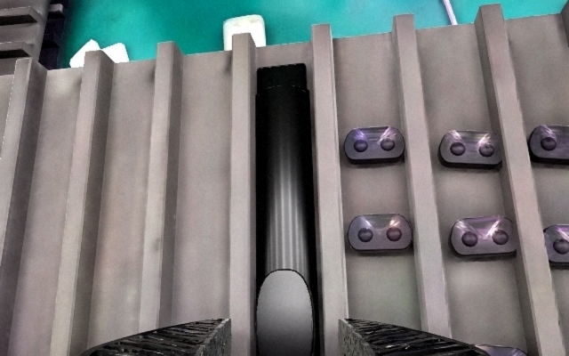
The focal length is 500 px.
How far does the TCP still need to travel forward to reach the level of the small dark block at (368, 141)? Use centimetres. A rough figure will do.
3cm

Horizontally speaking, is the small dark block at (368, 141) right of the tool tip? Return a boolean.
true

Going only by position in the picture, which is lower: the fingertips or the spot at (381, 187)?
the fingertips

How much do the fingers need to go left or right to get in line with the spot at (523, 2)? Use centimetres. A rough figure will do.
right 20cm

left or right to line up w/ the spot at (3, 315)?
left

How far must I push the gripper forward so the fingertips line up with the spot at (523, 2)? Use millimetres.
271mm

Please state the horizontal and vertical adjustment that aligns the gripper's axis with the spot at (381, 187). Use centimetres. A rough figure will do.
right 4cm and up 4cm

